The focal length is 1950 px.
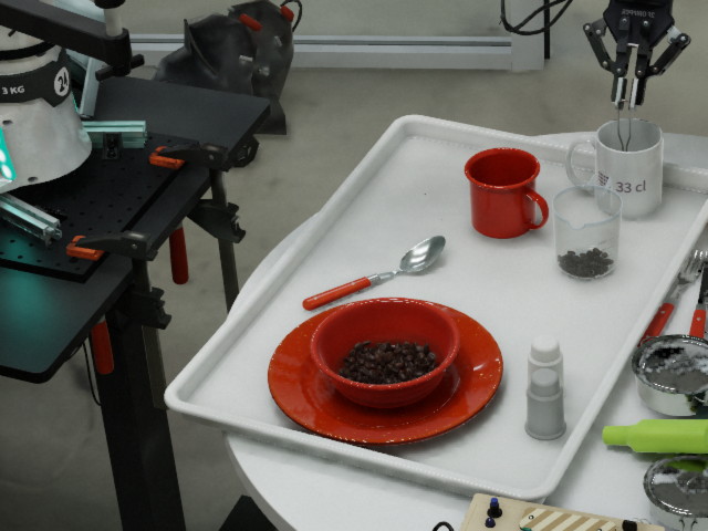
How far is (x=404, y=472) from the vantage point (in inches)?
79.38

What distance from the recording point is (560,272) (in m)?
2.297

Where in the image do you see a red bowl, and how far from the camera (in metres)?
(337, 340), 2.164 metres

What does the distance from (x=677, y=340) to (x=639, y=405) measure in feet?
0.284

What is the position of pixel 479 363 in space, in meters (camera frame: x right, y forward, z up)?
(0.138, 2.142, -0.108)

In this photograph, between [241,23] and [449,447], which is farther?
[241,23]

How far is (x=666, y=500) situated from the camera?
193.2 cm

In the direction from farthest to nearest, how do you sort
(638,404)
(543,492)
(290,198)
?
(290,198) → (638,404) → (543,492)

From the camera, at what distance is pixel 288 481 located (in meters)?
2.034

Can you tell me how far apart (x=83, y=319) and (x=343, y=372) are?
300 mm

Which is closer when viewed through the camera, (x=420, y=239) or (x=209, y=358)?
(x=209, y=358)

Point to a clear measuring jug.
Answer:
[575, 230]

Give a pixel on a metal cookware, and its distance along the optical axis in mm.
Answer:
(677, 366), 2081 mm

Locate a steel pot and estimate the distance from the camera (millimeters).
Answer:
(673,403), 2061 millimeters

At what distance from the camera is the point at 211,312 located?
138.54 inches

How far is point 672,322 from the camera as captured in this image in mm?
2213

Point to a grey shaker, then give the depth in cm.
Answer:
(549, 414), 203.3 cm

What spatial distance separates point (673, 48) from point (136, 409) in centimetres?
81.5

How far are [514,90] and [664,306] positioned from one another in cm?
192.1

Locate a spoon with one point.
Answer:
[434, 243]

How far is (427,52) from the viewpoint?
4.175m

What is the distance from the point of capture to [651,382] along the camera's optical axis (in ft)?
6.786

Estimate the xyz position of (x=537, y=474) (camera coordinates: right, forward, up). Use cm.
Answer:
(18.9, 200.9, -21.5)
